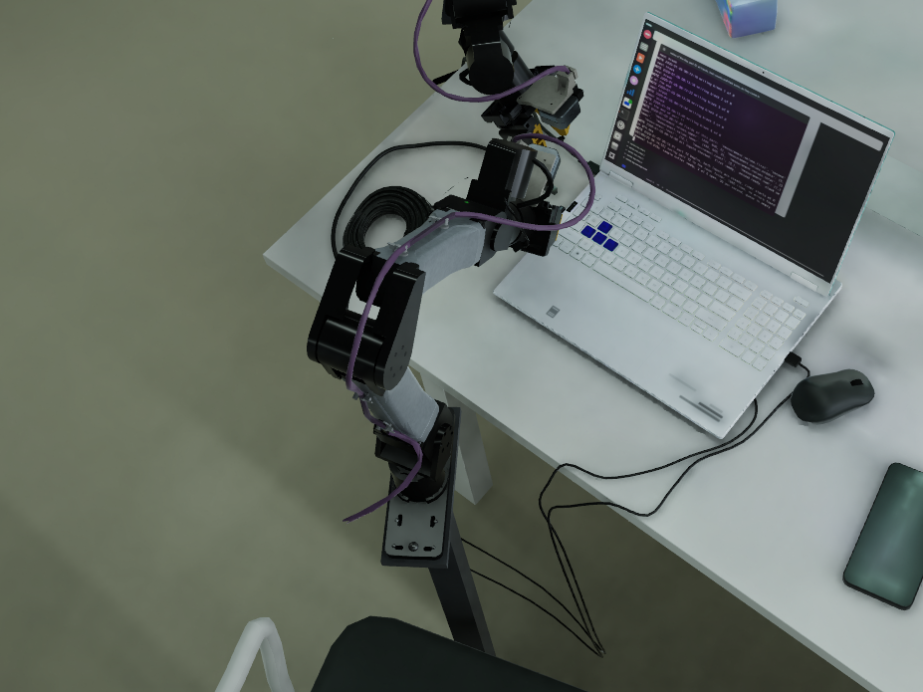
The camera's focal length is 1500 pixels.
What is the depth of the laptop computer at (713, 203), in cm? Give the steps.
Physical size ≈ 41.9 cm
Edge pixels: (620, 375), (783, 76)
Apparent size = sqrt((783 - 620)^2 + (375 - 76)^2) = 341 px
Distance = focal length * physical size / apparent size = 1500 * 41.9 / 341 = 184.3 cm
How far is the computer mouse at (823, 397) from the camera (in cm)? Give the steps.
Physical size ≈ 9.9 cm
Edge pixels: (794, 411), (867, 377)
Apparent size = sqrt((867 - 794)^2 + (411 - 377)^2) = 81 px
Distance = focal length * physical size / apparent size = 1500 * 9.9 / 81 = 183.3 cm
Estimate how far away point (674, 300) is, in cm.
191.8
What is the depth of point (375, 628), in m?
2.125
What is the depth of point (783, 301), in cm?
189.1
